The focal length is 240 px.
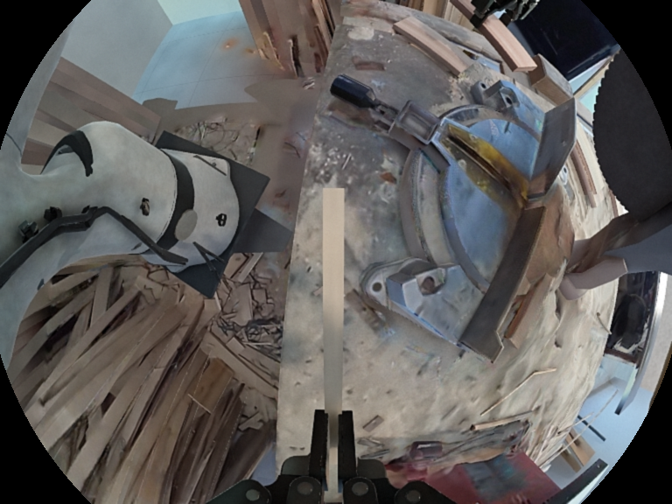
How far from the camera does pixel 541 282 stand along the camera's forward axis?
0.841 ft

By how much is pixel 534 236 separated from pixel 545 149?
0.17 m

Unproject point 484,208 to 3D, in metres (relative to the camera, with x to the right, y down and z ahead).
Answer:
(0.192, -0.056, 0.269)

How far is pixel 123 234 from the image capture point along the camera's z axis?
0.13 m

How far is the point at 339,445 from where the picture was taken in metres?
0.08

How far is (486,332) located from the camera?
0.23 meters

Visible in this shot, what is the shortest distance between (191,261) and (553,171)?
0.52 metres

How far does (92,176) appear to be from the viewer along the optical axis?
0.09 m

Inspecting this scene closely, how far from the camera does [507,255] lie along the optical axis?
0.863 feet

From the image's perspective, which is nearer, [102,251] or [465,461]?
[102,251]

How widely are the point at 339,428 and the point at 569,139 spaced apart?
425 millimetres

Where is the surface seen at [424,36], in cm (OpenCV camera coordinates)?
(18.2, -44.2, 33.2)

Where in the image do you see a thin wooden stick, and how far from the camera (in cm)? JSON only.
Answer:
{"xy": [331, 361], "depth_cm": 9.4}

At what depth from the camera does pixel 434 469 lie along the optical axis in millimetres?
328

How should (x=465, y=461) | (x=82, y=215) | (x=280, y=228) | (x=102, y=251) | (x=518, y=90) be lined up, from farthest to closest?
(x=280, y=228), (x=465, y=461), (x=518, y=90), (x=102, y=251), (x=82, y=215)

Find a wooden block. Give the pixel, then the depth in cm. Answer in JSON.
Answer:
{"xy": [594, 183], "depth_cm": 32.8}

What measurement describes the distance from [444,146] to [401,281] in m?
0.18

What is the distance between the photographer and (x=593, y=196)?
1.119 ft

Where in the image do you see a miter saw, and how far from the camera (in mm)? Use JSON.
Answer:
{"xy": [486, 191], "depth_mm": 269}

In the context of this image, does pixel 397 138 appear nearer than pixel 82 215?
No
